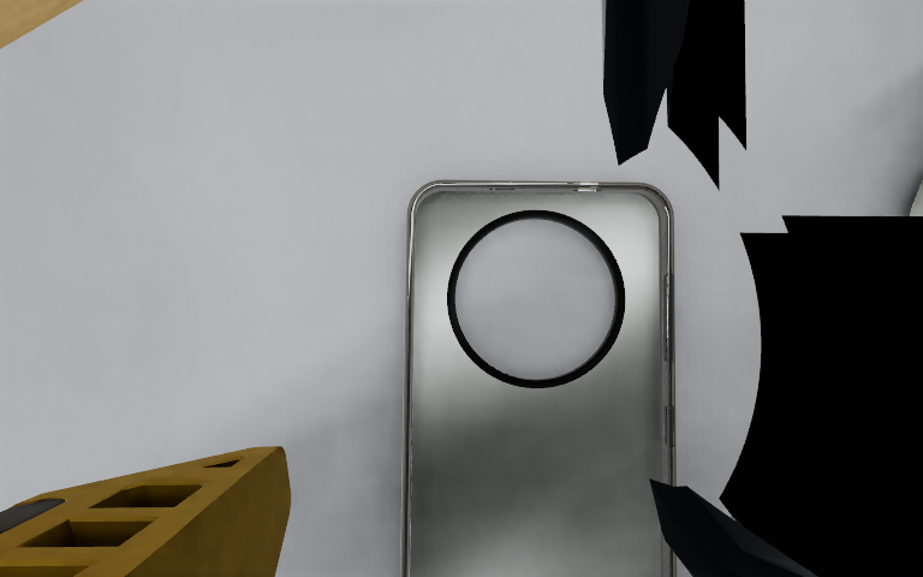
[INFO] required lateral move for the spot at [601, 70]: right
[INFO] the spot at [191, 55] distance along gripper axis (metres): 0.10
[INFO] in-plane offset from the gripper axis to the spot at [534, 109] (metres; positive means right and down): 0.01, -0.06
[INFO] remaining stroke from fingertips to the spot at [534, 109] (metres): 0.09
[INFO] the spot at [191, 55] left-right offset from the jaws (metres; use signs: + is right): -0.10
